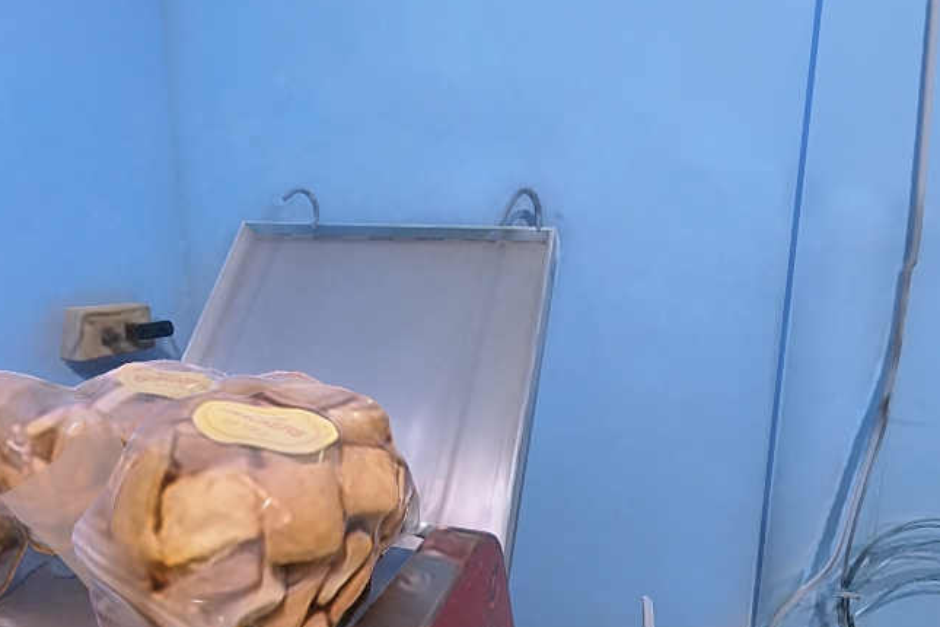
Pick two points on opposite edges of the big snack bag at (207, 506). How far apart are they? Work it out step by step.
True size: about 12.1 cm
Edges: (123, 453), (364, 605)
Size in the image = sqrt((364 - 123)^2 + (605 - 453)^2) = 285 px
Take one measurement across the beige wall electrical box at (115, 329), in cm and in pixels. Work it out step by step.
True size: about 7.4 cm
Edges: (114, 305), (118, 354)
Size in the image = sqrt((118 - 114)^2 + (354 - 305)^2) = 49 px
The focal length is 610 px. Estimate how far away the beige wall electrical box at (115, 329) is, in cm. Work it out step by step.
Distance from the camera = focal length * true size / size in the image = 610 * 7.4 / 49 = 92.1 cm
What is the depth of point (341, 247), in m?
0.882
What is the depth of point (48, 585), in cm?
33.1
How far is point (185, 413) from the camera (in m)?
0.270
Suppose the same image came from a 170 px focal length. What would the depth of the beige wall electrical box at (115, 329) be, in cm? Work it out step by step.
Distance from the camera = focal length * true size / size in the image = 170 * 7.4 / 49 = 25.7 cm
